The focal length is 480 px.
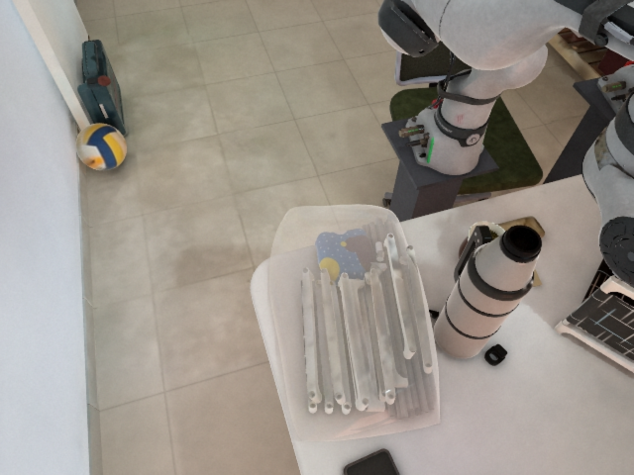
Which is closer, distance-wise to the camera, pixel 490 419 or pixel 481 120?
pixel 490 419

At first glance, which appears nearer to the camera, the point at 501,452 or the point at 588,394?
the point at 501,452

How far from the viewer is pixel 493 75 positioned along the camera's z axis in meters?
0.93

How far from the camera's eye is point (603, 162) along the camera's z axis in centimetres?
44.9

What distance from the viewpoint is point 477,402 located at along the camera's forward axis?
90.0 cm

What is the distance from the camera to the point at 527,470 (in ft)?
2.74

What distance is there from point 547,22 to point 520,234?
32.5cm

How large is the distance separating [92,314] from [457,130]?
1.44 metres

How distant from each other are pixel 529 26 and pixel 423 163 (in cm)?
74.3

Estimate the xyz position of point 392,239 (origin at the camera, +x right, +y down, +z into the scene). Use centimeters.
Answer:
(16.0, 0.5, 100.8)

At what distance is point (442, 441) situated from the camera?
33.86 inches

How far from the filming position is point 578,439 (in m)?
0.86

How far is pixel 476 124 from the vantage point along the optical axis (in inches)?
42.70

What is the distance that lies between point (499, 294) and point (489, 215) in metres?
0.47

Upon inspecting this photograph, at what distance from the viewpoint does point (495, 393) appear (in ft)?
2.99

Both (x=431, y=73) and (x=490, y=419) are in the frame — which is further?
(x=431, y=73)

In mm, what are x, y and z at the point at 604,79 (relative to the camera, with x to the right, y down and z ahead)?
(844, -463, 1402)
